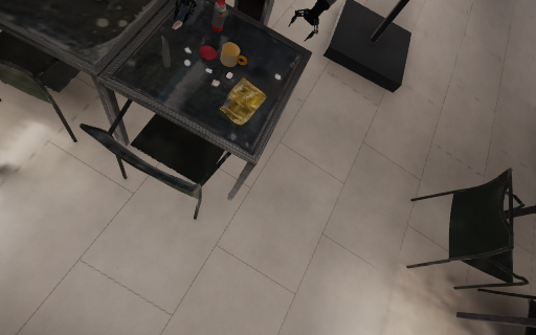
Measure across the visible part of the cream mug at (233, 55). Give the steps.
Actual size ≈ 11.7 cm
Edge pixels: (233, 43), (233, 66)
Size in the image = 66 - 43 = 23 px
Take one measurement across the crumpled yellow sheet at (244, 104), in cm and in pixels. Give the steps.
Actual size ≈ 15.3 cm
Edge pixels: (230, 92), (254, 112)
Size in the image = sqrt((254 - 230)^2 + (112 - 92)^2) = 31 px
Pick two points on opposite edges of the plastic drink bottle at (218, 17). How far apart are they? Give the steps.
Actual size ≈ 13.9 cm
Edge pixels: (216, 31), (220, 5)
Size in the image = sqrt((220 - 216)^2 + (31 - 5)^2) = 26 px
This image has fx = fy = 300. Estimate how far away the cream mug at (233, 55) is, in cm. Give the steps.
Depth = focal length * actual size / size in the image = 300 * 11.7 / 23 = 152.6 cm
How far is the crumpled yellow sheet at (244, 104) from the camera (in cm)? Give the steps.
Depth = focal length * actual size / size in the image = 300 * 15.3 / 31 = 148.1 cm
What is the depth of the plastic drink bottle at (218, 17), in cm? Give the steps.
Depth = focal length * actual size / size in the image = 300 * 13.9 / 26 = 160.4 cm
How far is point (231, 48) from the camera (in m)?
1.534
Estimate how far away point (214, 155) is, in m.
1.631
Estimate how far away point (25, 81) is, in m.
1.391
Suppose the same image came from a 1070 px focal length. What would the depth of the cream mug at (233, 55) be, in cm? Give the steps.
Depth = focal length * actual size / size in the image = 1070 * 11.7 / 23 = 544.3 cm
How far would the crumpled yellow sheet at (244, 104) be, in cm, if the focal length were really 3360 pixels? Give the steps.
Depth = focal length * actual size / size in the image = 3360 * 15.3 / 31 = 1658.3 cm
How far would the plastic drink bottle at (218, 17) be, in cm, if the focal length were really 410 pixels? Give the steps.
Depth = focal length * actual size / size in the image = 410 * 13.9 / 26 = 219.2 cm
